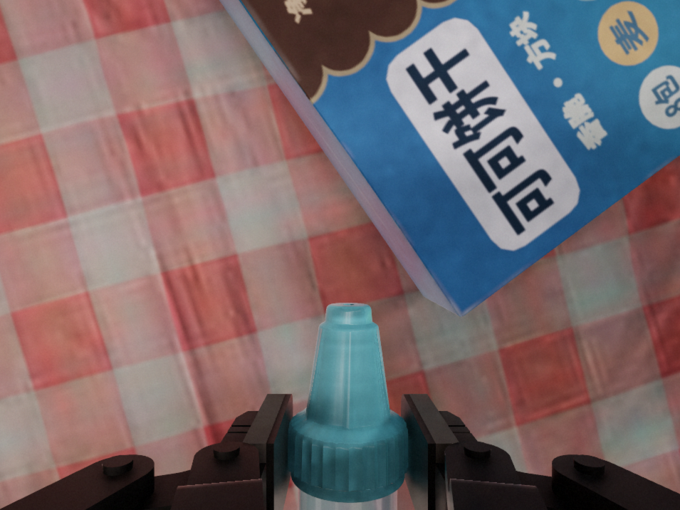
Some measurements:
<question>Judging by depth only, is the point at (495, 458) nearer to the viewer than the point at (602, 2)? Format: JSON</question>
<answer>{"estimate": true}</answer>
<question>Which is nearer to the camera, would you say: the point at (602, 82) or the point at (33, 139)? Format: JSON</question>
<answer>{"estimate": "point at (602, 82)"}</answer>
<question>Q: distance between the point at (602, 2) and the point at (303, 97)? (Unit: centimetres) Format: JSON</question>
<answer>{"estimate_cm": 9.2}</answer>
<question>Less than 35 cm between the lens and the point at (663, 336)? Format: JSON</question>
<answer>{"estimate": true}</answer>
<question>Is the point at (303, 97) less than 7 cm away from where the picture was taken? Format: JSON</question>
<answer>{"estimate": false}</answer>
<question>The point at (123, 186) — depth? (Unit: centimetres) Format: JSON</question>
<answer>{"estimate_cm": 18.4}</answer>
